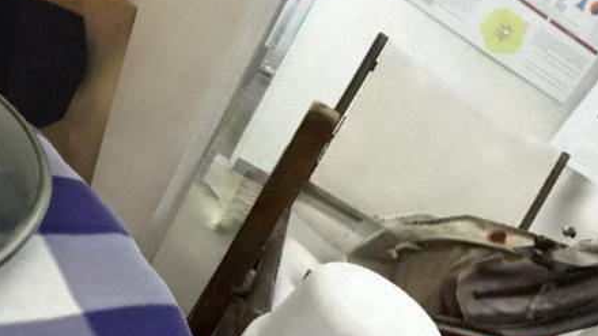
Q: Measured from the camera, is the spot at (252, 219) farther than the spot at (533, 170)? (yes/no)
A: No
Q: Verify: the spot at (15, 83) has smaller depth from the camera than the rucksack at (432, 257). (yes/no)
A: Yes
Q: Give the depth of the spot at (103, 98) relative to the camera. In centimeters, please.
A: 79
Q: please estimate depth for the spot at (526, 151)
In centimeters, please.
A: 88
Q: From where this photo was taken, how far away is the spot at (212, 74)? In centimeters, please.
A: 96
